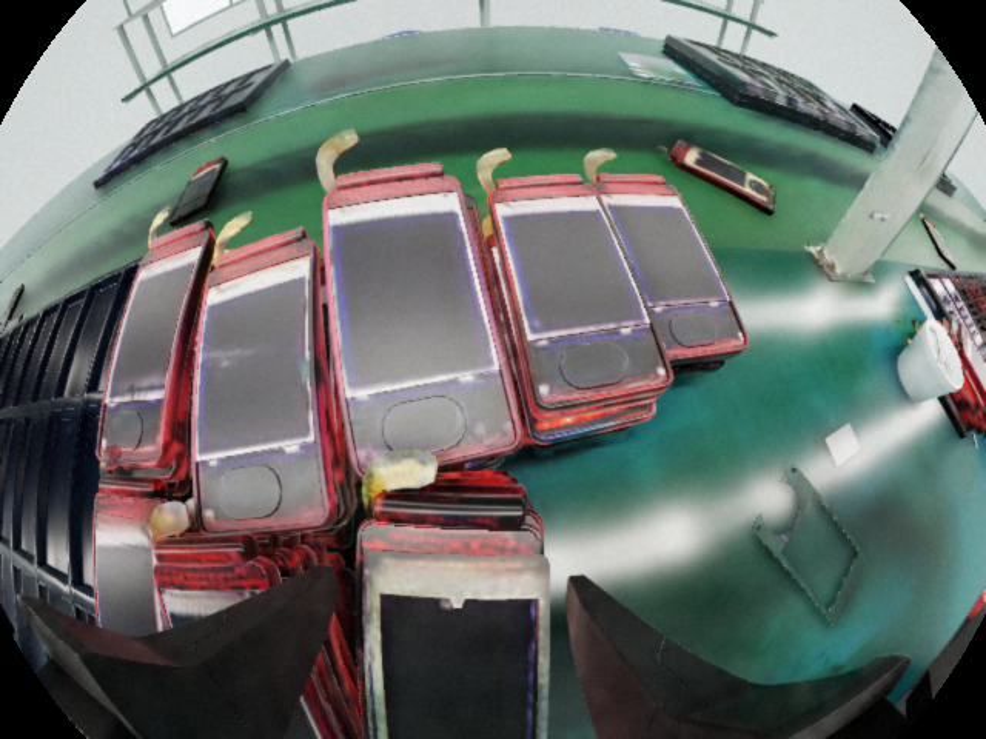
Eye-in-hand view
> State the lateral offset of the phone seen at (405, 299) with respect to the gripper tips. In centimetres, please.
Looks like 1.6 cm to the left.
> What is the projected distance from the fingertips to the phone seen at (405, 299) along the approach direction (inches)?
It's 1.6 in.
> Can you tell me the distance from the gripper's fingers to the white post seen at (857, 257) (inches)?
The white post seen at (857, 257) is 14.9 in away.
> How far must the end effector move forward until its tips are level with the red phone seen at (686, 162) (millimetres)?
221 mm or so.
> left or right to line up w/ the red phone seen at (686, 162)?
For the red phone seen at (686, 162), it's right.
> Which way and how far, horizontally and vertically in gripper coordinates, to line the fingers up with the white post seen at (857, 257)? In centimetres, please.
The alignment correction needed for the white post seen at (857, 257) in the gripper's frame is 32.4 cm to the right and 14.1 cm up.
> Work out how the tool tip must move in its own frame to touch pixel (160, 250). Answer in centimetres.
The fingertips will meet pixel (160, 250) after a gripper-frame move of 15.1 cm to the left, 11.2 cm up and 5.3 cm forward.
